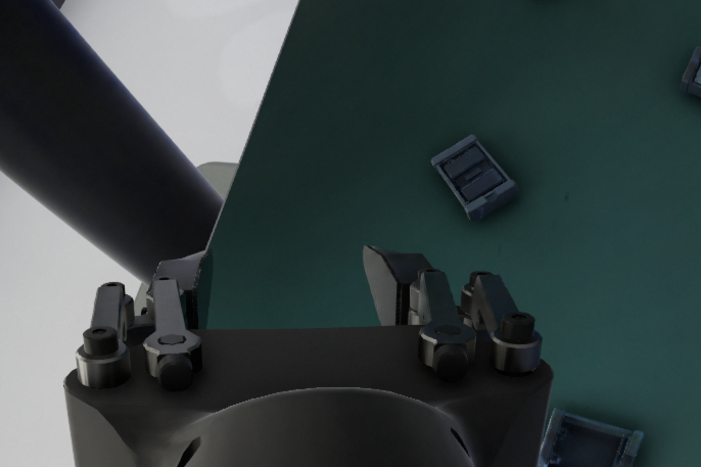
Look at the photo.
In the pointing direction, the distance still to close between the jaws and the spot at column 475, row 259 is 11.8 cm.
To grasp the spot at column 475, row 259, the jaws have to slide right.
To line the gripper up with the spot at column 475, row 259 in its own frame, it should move 11.0 cm right and 4.0 cm down.
